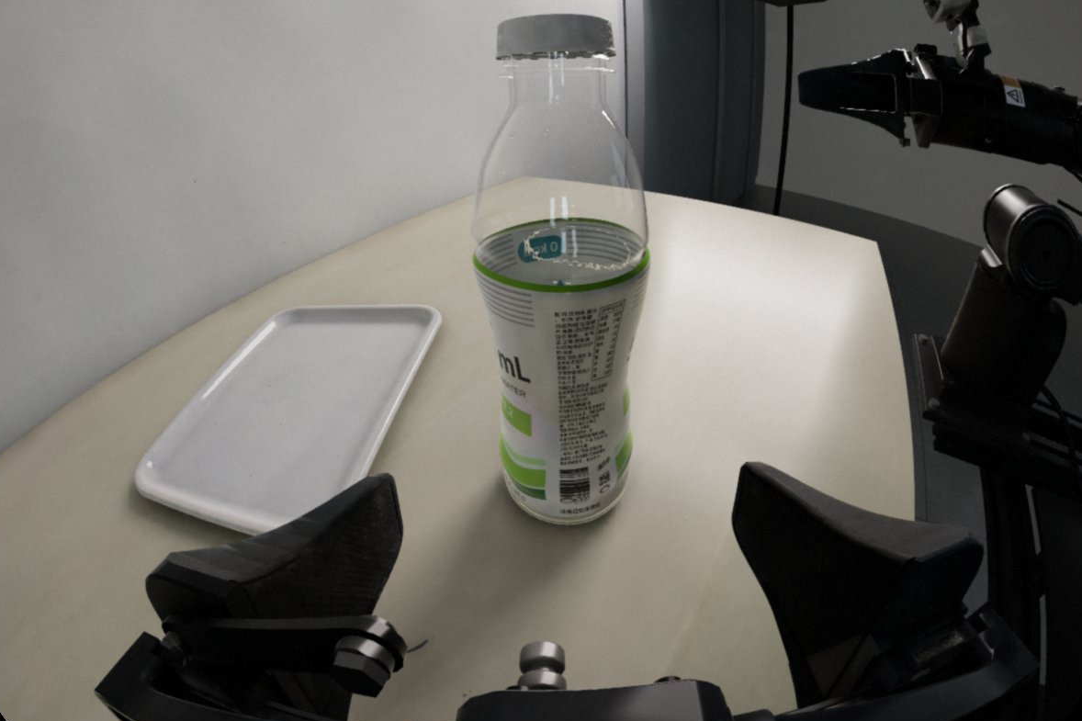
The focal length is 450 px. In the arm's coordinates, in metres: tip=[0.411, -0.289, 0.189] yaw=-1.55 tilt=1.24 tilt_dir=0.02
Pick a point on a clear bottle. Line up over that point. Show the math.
Clear bottle: at (547, 229)
Spot straight below the gripper: (566, 630)
Gap right in the picture ≈ -0.004 m
Gap up in the picture ≈ 0.058 m
Picture right, in the arm's axes = (cos(yaw), sin(yaw)) = (cos(-1.55), sin(-1.55)) = (0.021, -1.000)
Picture up, in the arm's axes = (-sin(yaw), cos(yaw)) = (1.000, 0.021)
Move = gap right * picture right + gap up * picture up = -0.004 * (0.021, -1.000) + 0.058 * (1.000, 0.021) = (0.058, 0.005) m
New position = tip + move = (0.411, -0.289) + (0.058, 0.005) = (0.469, -0.284) m
Length of the move = sqrt(0.058^2 + 0.005^2) = 0.058 m
Lined up before moving (within 0.02 m)? 0.058 >= 0.02, so no
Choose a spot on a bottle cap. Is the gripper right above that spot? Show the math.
Bottle cap: at (553, 38)
Spot straight below the gripper: (566, 630)
Gap right in the picture ≈ 0.001 m
Gap up in the picture ≈ 0.070 m
Picture right, in the arm's axes = (cos(yaw), sin(yaw)) = (cos(-1.55), sin(-1.55)) = (0.021, -1.000)
Picture up, in the arm's axes = (-sin(yaw), cos(yaw)) = (1.000, 0.021)
Move = gap right * picture right + gap up * picture up = 0.001 * (0.021, -1.000) + 0.070 * (1.000, 0.021) = (0.070, 0.000) m
New position = tip + move = (0.411, -0.289) + (0.070, 0.000) = (0.481, -0.289) m
Length of the move = sqrt(0.070^2 + 0.000^2) = 0.070 m
Lined up (within 0.02 m)? 0.070 >= 0.02, so no
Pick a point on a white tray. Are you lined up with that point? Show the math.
White tray: at (330, 373)
Spot straight below the gripper: (566, 630)
Gap right in the picture ≈ -0.186 m
Gap up in the picture ≈ 0.195 m
Picture right, in the arm's axes = (cos(yaw), sin(yaw)) = (cos(-1.55), sin(-1.55)) = (0.021, -1.000)
Picture up, in the arm's axes = (-sin(yaw), cos(yaw)) = (1.000, 0.021)
Move = gap right * picture right + gap up * picture up = -0.186 * (0.021, -1.000) + 0.195 * (1.000, 0.021) = (0.191, 0.190) m
New position = tip + move = (0.411, -0.289) + (0.191, 0.190) = (0.602, -0.099) m
Length of the move = sqrt(0.191^2 + 0.190^2) = 0.269 m
Lined up (within 0.02 m)? 0.269 >= 0.02, so no
